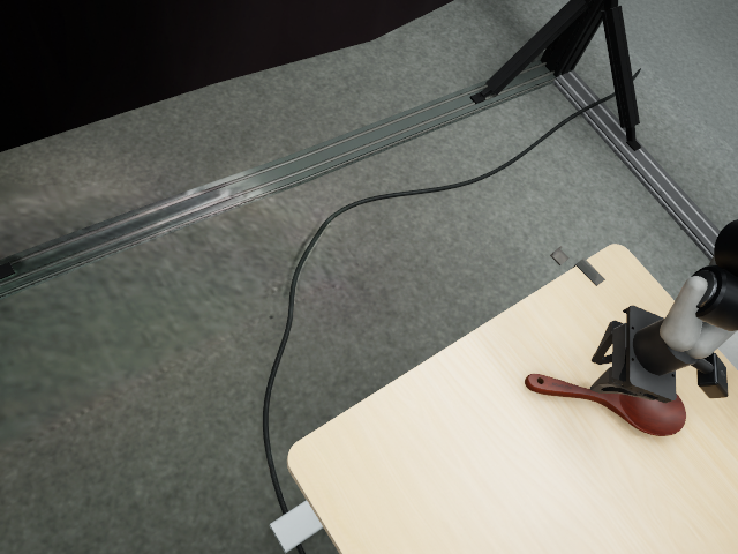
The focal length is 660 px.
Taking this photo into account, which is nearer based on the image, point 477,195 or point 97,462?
point 97,462

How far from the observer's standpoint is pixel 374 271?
161.9 centimetres

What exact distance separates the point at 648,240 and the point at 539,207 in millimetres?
318

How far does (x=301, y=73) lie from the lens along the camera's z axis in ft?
6.19

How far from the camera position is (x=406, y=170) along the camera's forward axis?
5.859ft

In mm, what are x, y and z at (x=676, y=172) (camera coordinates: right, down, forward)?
(913, -310, 1959)

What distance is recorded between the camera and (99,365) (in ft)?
4.58

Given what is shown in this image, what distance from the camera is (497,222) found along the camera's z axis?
175.7 centimetres

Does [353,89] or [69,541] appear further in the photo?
[353,89]

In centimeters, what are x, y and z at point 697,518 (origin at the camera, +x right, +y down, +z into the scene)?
(40.4, 29.8, 81.3)

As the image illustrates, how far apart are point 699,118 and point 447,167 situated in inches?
35.34

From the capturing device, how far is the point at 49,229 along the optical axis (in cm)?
152.2

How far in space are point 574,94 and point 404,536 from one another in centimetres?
163.8

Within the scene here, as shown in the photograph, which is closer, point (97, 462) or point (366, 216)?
point (97, 462)

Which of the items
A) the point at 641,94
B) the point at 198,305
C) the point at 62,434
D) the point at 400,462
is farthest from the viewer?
the point at 641,94

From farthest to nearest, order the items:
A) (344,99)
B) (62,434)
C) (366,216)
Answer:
(344,99) > (366,216) > (62,434)

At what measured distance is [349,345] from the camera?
1.51m

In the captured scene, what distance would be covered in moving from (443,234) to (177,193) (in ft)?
2.22

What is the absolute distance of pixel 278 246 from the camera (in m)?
1.60

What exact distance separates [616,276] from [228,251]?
92.8cm

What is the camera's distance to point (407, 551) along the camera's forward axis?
2.415ft

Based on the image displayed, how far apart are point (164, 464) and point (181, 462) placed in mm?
34

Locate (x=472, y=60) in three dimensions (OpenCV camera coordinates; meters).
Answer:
(0.318, -0.667, 2.034)
